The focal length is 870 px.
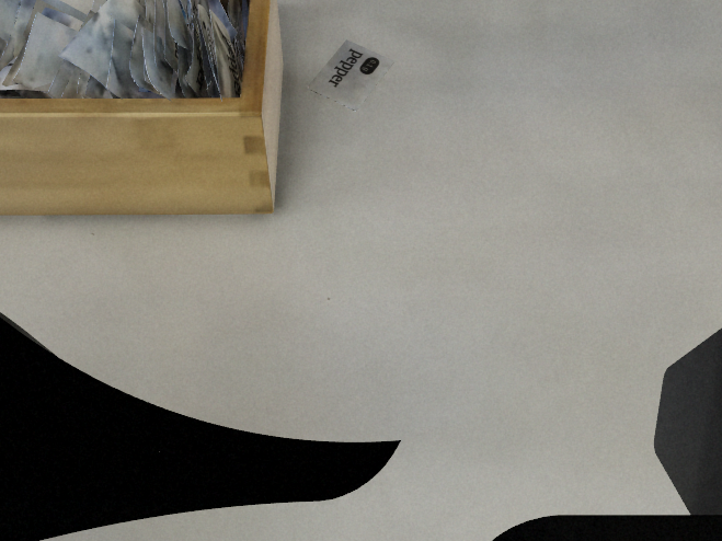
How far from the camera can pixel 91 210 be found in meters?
0.36

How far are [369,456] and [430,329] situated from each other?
0.32 meters

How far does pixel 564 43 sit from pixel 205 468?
43.2cm

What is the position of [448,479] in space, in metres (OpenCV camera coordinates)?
(0.031, 0.073, 0.303)

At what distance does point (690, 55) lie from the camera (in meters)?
0.42

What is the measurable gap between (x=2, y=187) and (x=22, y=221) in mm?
20

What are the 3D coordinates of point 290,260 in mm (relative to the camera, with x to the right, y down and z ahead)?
(-28, -4, 353)

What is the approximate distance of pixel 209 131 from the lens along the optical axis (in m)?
0.32

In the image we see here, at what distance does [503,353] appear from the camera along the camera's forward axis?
12.98 inches

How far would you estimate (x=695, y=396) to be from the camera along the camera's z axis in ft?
0.32

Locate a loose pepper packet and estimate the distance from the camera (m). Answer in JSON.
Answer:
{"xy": [350, 71], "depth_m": 0.408}

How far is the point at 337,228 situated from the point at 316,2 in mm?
140

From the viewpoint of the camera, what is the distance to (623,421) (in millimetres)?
315

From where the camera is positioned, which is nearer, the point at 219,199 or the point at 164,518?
the point at 164,518

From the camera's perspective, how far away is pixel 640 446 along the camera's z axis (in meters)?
0.31

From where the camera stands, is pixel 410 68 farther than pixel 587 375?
Yes

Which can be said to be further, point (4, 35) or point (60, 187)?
point (60, 187)

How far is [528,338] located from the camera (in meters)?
0.33
